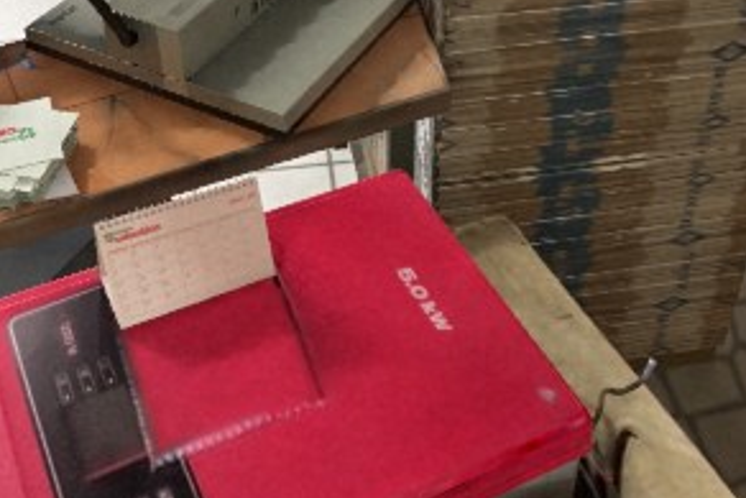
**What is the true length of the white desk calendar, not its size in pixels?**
around 0.2 metres

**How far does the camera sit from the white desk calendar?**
Looks like 1.3 metres.

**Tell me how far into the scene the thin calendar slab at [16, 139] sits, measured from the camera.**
1.5 metres.

